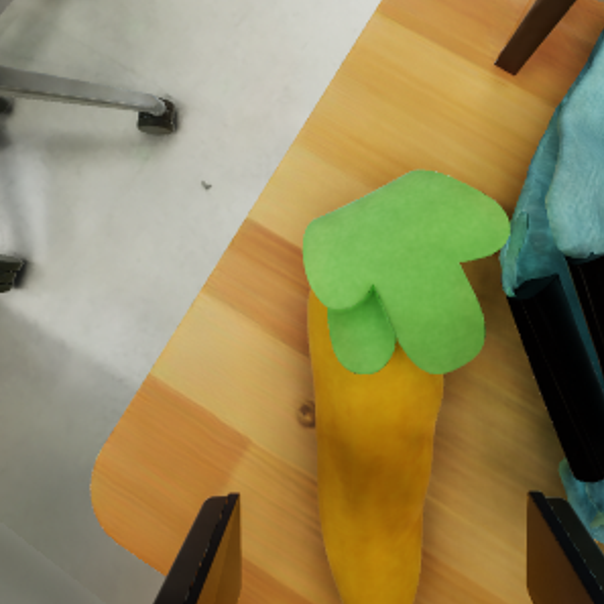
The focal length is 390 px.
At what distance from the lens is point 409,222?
89 mm

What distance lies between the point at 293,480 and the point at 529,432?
0.253 ft

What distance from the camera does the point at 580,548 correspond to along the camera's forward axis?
0.235ft

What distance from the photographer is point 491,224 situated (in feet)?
0.267

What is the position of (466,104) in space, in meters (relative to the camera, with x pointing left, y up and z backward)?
(-0.061, 0.073, -0.116)

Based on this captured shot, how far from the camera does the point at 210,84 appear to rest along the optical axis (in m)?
0.695

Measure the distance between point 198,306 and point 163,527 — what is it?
0.221 feet

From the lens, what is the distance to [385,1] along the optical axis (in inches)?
4.53

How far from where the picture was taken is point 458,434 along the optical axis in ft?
0.438

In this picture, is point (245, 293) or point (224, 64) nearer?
point (245, 293)

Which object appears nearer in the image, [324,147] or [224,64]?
[324,147]

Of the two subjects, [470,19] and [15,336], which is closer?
[470,19]

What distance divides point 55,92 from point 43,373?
1.577 feet

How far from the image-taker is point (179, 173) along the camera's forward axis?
728 millimetres

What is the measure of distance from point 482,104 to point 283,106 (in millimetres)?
651

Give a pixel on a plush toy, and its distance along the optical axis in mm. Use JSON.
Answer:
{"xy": [403, 312], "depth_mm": 94}

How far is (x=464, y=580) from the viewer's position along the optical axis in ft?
0.457

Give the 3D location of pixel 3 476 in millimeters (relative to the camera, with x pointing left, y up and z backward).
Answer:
(471, -244, -845)
